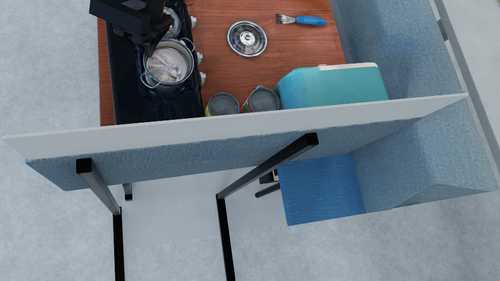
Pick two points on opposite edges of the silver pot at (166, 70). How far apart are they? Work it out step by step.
Real size ~ 9.9 cm
Edges: (143, 63), (194, 62)
Size in pixels = sqrt((194 - 143)**2 + (63 - 62)**2) = 51 px
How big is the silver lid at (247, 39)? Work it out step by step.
Real size ~ 9.9 cm
Edges: (232, 24), (261, 53)
Size in pixels = sqrt((261 - 232)**2 + (53 - 24)**2) = 41 px
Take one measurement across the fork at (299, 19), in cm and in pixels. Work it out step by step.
Real size ~ 11.8 cm
Edges: (281, 18), (326, 22)
Size in pixels = sqrt((326 - 281)**2 + (22 - 18)**2) = 45 px
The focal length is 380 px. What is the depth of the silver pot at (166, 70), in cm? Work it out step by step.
Depth = focal length * real size / size in pixels = 380 * 9.9 / 51 = 73.8 cm
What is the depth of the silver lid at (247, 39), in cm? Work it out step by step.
Depth = focal length * real size / size in pixels = 380 * 9.9 / 41 = 91.8 cm
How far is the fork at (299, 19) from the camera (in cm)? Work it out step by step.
Depth = focal length * real size / size in pixels = 380 * 11.8 / 45 = 99.6 cm
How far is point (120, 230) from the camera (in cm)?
130.5
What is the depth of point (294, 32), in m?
0.954
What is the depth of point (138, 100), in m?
0.752
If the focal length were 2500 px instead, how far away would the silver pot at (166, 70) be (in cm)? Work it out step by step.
Depth = focal length * real size / size in pixels = 2500 * 9.9 / 51 = 485.3 cm
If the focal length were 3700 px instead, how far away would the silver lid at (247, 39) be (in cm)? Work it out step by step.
Depth = focal length * real size / size in pixels = 3700 * 9.9 / 41 = 893.4 cm
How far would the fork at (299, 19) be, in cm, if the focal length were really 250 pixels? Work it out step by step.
Depth = focal length * real size / size in pixels = 250 * 11.8 / 45 = 65.6 cm
